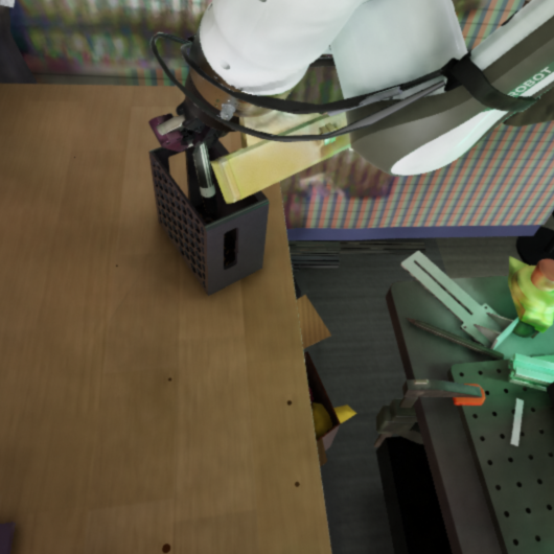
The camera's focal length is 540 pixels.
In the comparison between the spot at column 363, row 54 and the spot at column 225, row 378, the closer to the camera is the spot at column 363, row 54.
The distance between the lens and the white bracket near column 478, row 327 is 72cm.
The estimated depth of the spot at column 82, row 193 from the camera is 76cm.
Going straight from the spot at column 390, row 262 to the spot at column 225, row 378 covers 126cm.
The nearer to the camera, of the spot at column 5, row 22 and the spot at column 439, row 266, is the spot at column 5, row 22.
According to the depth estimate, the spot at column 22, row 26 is 103cm from the camera.
